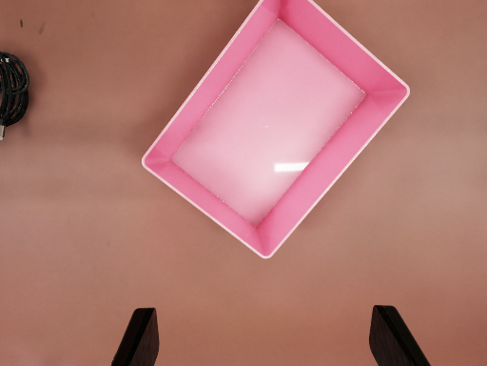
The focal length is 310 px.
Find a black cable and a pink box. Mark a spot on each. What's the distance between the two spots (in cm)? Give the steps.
Black cable: pixel (26, 74), depth ~ 50.5 cm
Pink box: pixel (269, 94), depth ~ 53.8 cm
Difference across the image ~ 39.6 cm
Depth difference = 53.8 - 50.5 = 3.3 cm
Total distance = sqrt(difference across the image**2 + depth difference**2) = sqrt(39.6**2 + 3.3**2) = 39.7 cm
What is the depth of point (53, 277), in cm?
59.0
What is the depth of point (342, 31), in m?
0.43
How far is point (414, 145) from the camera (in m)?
0.56
